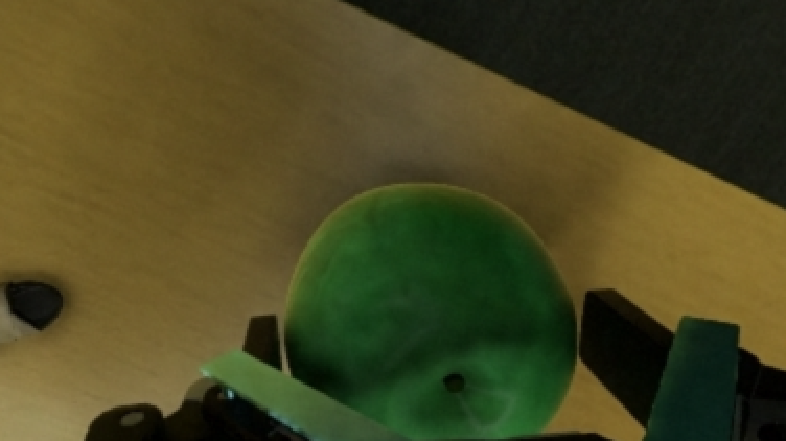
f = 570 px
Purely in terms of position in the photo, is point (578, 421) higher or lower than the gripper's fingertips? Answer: lower
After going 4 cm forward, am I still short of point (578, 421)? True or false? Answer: false
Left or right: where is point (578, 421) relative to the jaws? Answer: right
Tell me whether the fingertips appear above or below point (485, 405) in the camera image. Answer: above
